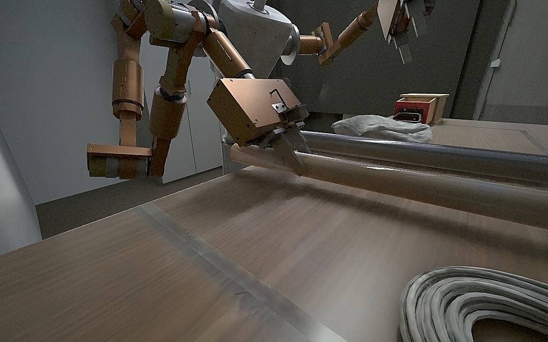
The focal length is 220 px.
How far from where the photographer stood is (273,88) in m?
0.366

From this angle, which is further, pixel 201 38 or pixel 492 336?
pixel 201 38

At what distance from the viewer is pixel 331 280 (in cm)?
18.3

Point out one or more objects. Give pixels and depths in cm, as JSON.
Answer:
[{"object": "shiny dark grey cylinder", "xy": [498, 166], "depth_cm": 36.5}, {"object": "wooden box", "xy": [440, 107], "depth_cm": 92.5}]

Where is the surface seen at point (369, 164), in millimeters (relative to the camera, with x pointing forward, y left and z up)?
(290, -125, 8)

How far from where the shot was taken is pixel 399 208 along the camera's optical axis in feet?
0.948

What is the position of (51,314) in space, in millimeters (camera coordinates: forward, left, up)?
(157, 157, -102)

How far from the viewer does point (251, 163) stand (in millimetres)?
389

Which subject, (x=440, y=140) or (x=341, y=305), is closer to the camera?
(x=341, y=305)

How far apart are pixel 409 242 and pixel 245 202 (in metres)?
0.195

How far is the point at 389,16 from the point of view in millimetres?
469

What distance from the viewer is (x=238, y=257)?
208 mm

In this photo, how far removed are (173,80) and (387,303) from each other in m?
0.430

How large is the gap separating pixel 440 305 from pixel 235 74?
13.76 inches

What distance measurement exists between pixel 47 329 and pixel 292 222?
0.693 ft

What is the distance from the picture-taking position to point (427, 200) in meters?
0.253

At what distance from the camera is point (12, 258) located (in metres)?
0.209
